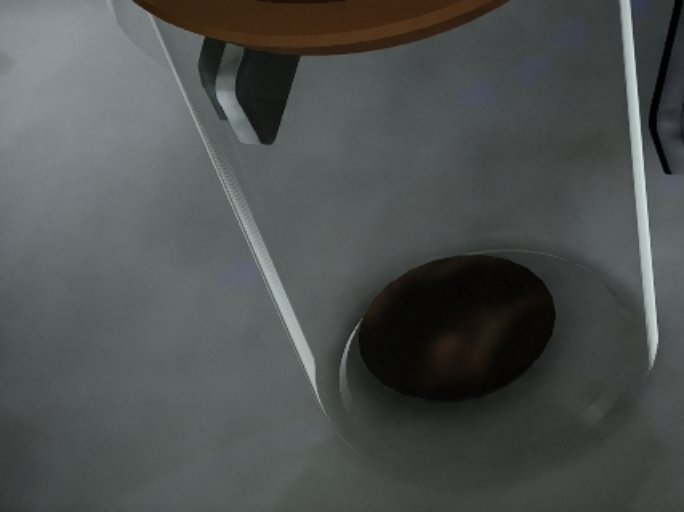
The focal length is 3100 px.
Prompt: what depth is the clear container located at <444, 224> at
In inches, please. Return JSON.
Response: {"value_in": 22.2}

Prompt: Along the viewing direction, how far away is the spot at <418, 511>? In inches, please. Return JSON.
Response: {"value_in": 24.5}

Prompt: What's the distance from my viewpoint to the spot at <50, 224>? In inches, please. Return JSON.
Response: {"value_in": 27.9}

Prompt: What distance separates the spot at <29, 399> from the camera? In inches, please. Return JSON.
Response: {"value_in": 26.3}

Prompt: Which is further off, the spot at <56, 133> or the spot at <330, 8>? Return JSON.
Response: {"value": "spot at <56, 133>"}

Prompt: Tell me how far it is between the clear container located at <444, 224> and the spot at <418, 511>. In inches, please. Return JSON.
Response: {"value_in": 3.3}

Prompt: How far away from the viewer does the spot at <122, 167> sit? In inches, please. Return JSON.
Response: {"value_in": 28.2}

